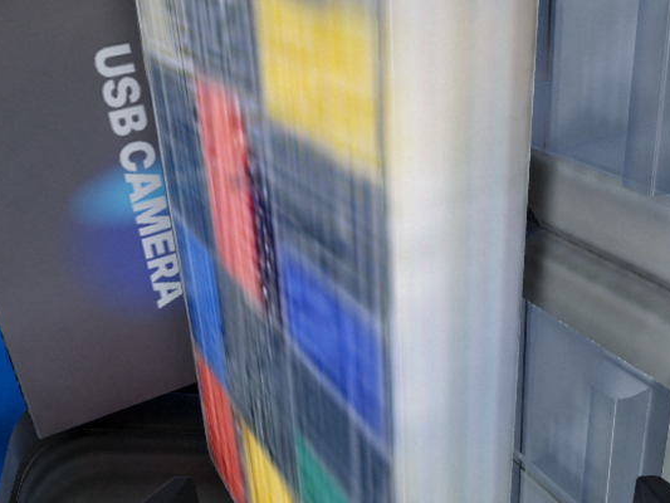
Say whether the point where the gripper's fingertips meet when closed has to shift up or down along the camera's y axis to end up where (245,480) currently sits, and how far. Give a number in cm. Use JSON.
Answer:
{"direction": "down", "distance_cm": 2.9}

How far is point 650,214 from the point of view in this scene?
158 millimetres

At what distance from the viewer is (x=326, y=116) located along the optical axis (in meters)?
0.11

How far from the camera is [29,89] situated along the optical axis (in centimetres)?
19.3

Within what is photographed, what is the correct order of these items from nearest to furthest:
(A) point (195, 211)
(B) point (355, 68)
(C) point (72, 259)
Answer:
(B) point (355, 68), (A) point (195, 211), (C) point (72, 259)

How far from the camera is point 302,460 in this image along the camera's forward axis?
0.16 meters

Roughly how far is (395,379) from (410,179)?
31 millimetres

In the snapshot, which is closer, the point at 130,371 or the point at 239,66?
the point at 239,66

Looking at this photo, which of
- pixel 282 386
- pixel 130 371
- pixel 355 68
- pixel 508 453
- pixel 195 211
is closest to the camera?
pixel 355 68

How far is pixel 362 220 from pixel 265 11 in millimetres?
39

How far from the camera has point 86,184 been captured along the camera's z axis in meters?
0.21

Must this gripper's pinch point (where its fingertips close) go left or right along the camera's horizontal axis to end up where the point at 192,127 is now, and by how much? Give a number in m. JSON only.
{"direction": "left", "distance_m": 0.044}

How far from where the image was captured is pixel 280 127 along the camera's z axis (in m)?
0.12

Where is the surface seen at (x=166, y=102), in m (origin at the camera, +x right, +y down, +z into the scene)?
(-0.042, -0.038, 0.190)

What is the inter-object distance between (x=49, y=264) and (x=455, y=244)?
0.14 metres

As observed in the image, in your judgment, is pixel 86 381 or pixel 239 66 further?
pixel 86 381

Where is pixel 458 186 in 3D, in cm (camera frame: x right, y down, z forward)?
(1.7, -0.9, 10.1)

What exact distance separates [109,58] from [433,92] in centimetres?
13.1

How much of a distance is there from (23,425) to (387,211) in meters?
0.21

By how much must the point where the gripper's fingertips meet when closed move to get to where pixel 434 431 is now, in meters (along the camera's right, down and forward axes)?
(0.005, -0.009, 0.010)

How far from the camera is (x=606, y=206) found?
0.17 meters

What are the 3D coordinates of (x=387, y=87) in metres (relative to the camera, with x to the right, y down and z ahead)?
(0.006, -0.020, 0.092)

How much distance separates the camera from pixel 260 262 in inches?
6.01

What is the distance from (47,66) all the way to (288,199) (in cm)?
9.8

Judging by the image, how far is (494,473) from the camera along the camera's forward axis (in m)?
0.13

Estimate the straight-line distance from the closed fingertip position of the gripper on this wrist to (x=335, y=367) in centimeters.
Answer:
3.1

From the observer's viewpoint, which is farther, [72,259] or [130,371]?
[130,371]
